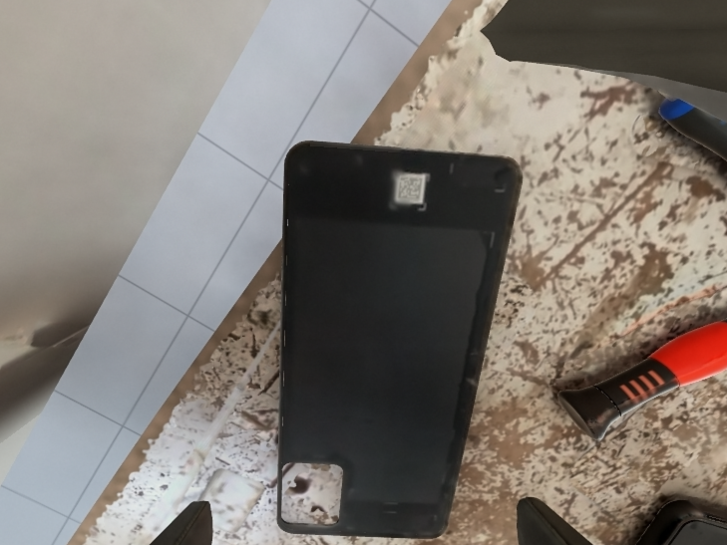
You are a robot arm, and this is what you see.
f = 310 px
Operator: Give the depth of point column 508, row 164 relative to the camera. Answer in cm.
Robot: 9.4 centimeters
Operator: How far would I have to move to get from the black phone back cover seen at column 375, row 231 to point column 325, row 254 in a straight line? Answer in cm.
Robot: 1.7 centimeters
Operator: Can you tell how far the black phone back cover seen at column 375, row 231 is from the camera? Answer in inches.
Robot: 3.8 inches
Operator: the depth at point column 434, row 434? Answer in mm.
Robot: 123 millimeters
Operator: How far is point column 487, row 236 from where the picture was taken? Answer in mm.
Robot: 100 millimeters
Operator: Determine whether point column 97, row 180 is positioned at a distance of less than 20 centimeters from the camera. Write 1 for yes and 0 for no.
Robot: 0
